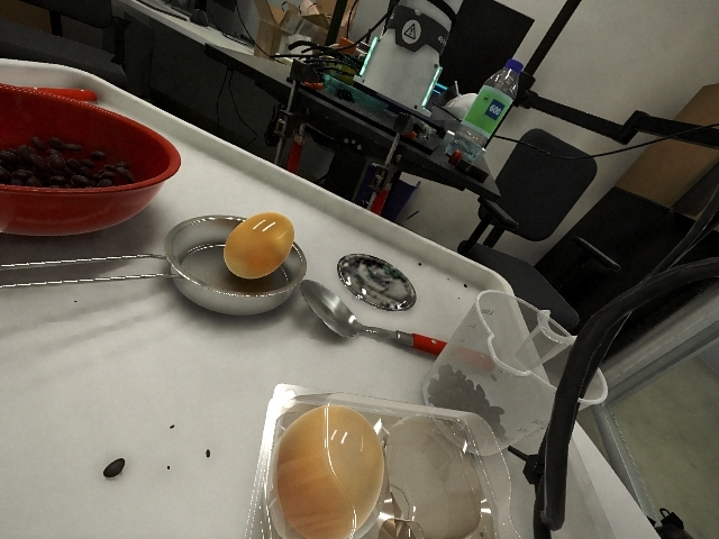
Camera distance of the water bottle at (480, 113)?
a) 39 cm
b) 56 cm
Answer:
b)
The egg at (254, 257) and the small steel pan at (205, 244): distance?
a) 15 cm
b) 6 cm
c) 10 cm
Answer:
b)
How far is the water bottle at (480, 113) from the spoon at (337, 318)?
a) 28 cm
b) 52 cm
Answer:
b)
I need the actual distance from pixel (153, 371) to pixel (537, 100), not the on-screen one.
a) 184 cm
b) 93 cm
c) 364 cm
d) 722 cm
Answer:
b)
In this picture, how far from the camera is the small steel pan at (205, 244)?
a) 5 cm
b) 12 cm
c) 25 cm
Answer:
c)
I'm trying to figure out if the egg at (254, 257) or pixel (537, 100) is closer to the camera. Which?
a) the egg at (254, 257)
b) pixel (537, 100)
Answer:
a)
